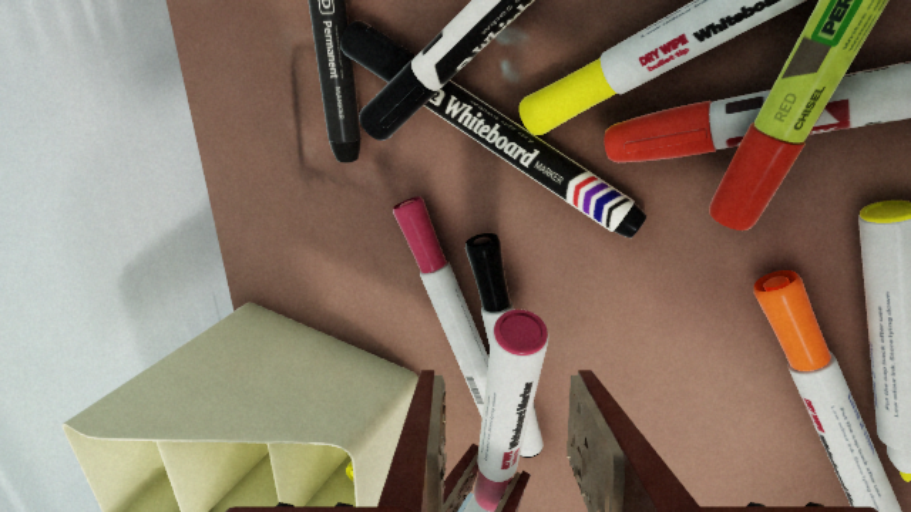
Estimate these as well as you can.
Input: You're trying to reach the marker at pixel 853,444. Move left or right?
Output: right
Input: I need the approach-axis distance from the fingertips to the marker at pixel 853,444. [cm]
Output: 6.6
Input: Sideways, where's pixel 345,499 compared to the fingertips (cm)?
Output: left 8.4
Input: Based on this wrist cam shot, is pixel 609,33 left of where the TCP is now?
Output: No.
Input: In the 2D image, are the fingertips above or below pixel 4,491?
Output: Above.
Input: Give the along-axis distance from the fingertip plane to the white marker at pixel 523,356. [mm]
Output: 15
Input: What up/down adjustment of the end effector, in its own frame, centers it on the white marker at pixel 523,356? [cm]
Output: up 1.0
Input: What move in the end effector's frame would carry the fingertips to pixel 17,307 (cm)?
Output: left 27.0, down 2.3 and forward 18.8
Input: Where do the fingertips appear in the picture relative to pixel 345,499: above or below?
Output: Above.
